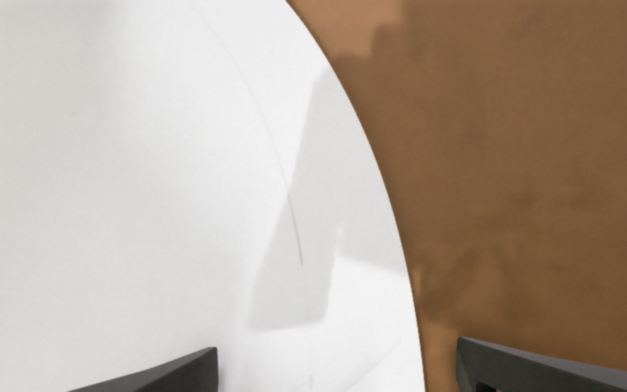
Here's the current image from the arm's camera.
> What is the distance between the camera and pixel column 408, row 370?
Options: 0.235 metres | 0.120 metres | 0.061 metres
0.120 metres
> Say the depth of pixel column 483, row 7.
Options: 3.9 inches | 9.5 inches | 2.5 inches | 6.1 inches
6.1 inches
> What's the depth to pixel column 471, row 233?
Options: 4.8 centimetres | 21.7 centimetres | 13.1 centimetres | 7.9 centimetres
13.1 centimetres
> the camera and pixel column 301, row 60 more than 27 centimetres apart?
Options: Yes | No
No
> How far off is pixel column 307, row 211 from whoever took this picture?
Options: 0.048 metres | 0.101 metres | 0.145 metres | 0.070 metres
0.145 metres
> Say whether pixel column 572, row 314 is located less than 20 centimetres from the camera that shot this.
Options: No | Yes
Yes
